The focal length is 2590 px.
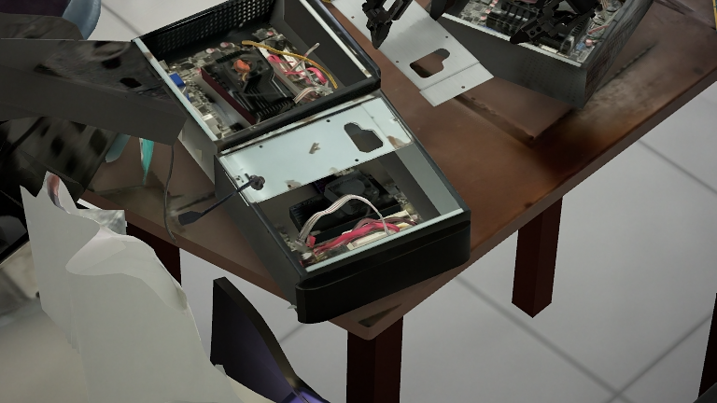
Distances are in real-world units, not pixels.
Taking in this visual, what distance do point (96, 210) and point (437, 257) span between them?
34.7 cm

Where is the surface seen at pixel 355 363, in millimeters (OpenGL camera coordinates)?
(-3, -168, -2685)

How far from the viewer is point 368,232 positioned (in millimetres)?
2618

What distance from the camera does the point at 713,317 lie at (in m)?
3.35

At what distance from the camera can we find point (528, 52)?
9.190 feet

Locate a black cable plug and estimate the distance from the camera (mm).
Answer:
[196,215], 2467 mm

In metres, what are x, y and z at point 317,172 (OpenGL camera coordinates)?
(-0.042, 0.030, -2.664)

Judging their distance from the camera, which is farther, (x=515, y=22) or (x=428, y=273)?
(x=515, y=22)

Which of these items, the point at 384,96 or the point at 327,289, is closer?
the point at 327,289

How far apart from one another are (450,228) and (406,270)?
0.06 metres

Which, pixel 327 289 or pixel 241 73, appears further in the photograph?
pixel 241 73

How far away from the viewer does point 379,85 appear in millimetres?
2763

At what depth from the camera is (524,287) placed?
11.929ft

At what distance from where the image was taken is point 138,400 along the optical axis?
2.57 meters

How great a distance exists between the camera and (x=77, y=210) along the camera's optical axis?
2.55m

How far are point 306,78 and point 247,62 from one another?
67 millimetres

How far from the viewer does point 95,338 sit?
8.202ft

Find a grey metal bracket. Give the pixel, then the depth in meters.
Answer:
[416, 40], 2.633 meters

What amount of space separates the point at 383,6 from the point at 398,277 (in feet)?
0.93
